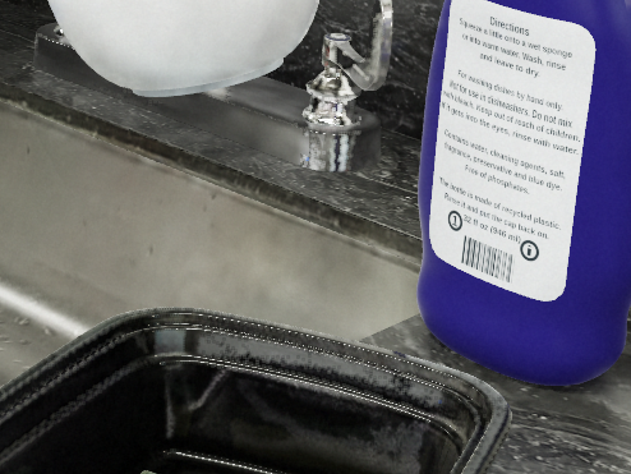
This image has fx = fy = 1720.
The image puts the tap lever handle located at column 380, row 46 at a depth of 807 mm.
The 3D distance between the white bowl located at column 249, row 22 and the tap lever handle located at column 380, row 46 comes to 141 mm.
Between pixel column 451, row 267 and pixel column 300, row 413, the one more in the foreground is pixel column 300, row 413.
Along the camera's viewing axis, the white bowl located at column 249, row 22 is 677 mm out.
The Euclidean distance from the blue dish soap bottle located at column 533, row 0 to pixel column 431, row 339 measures 161 mm.
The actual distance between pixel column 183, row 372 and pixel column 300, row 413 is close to 45 mm.
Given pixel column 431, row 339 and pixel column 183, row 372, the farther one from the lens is pixel column 431, row 339.
